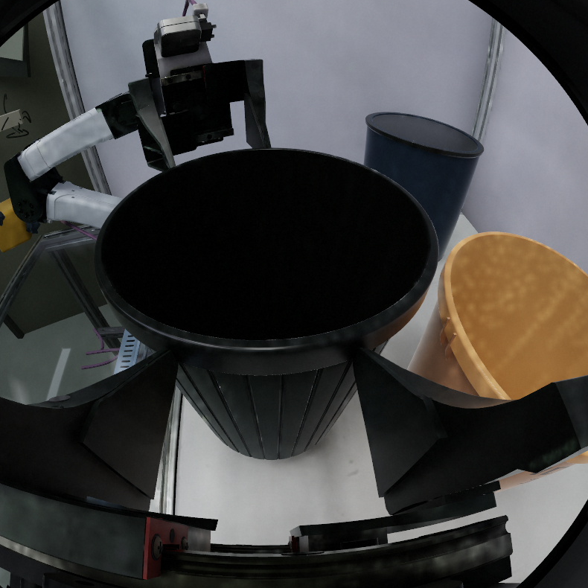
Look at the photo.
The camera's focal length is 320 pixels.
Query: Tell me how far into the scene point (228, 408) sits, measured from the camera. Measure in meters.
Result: Estimated at 0.210 m.
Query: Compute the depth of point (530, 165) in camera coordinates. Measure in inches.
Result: Point (530, 165) sits about 22.5 in away.
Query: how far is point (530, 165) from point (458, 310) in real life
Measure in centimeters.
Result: About 52.0 cm apart.
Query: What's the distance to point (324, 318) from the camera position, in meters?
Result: It's about 0.411 m away.
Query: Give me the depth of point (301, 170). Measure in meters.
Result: The camera is 0.306 m from point (301, 170).
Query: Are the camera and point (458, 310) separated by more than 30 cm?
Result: yes
